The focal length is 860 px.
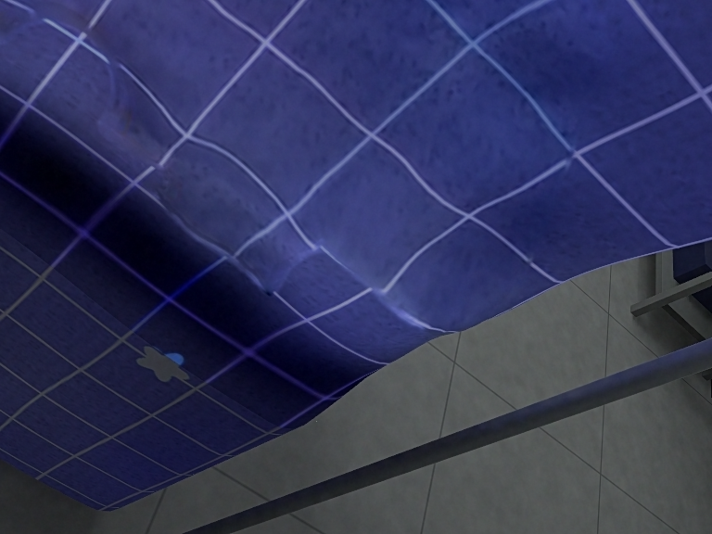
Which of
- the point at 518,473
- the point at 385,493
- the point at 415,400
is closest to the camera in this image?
the point at 385,493

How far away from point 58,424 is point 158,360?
0.27 meters

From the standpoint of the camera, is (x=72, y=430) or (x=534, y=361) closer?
(x=72, y=430)

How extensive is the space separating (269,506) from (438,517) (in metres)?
0.89

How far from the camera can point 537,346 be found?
238.3 centimetres

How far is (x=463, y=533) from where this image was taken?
1.91 metres

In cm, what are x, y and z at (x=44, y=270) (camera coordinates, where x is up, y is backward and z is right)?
(-0.3, -90.9, -33.0)

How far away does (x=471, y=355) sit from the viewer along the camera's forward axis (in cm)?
217.7

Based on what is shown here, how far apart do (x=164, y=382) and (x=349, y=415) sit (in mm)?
882

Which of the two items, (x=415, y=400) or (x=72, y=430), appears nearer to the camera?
(x=72, y=430)

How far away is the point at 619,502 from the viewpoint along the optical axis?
7.687 ft

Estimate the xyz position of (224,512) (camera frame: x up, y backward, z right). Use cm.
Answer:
(-43.9, -153.9, -23.5)

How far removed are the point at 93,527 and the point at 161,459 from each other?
1.070 feet

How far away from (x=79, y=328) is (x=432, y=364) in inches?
48.04

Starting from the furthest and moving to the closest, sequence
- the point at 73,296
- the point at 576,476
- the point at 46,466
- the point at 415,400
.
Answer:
the point at 576,476 > the point at 415,400 > the point at 46,466 > the point at 73,296

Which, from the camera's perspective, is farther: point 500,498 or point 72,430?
point 500,498

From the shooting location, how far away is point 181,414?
1037 millimetres

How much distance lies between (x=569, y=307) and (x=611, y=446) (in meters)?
0.42

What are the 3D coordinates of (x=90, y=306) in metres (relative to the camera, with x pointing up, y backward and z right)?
(-0.042, -0.926, -0.286)

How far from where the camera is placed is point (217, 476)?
1.56 metres

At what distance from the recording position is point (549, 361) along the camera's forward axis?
7.850 ft

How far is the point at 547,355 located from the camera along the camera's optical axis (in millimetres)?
2397

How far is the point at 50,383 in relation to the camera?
106.4cm
